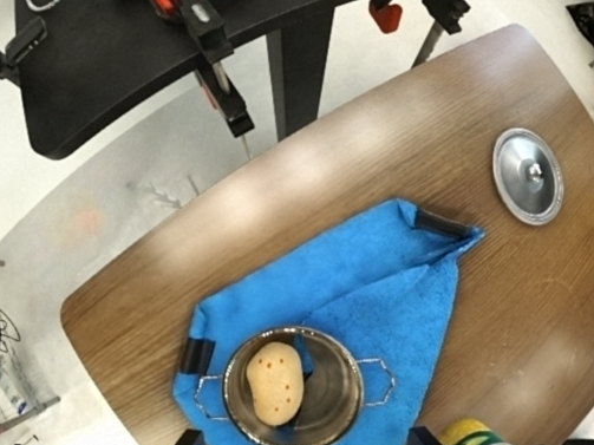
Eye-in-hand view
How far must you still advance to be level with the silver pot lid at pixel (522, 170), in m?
0.117 meters or so.
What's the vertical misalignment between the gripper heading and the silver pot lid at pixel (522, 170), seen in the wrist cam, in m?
0.165 meters up in the wrist view.
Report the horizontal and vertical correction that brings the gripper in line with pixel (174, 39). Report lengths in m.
Jog 0.094 meters left and 0.241 meters up.
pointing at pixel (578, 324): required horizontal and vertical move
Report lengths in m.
Jog 0.300 meters right and 0.008 meters up.
